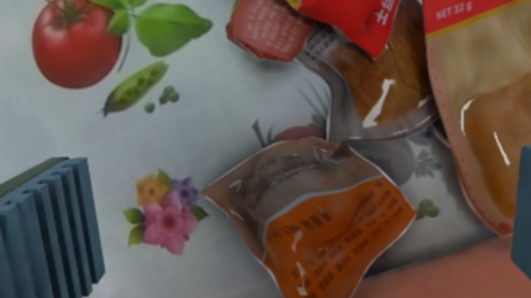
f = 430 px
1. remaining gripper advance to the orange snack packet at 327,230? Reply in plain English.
For the fingertips to be even with the orange snack packet at 327,230, the arm must advance 13.7 cm.
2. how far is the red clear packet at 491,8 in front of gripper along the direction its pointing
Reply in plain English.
To be level with the red clear packet at 491,8, the gripper must still advance 14.7 cm.
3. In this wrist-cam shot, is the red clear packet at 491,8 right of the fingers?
yep
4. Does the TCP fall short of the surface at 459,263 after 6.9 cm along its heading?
yep
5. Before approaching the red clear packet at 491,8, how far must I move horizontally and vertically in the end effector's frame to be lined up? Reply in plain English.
To center the red clear packet at 491,8 on the tool axis, the gripper moves 9.8 cm to the right and 4.2 cm up.
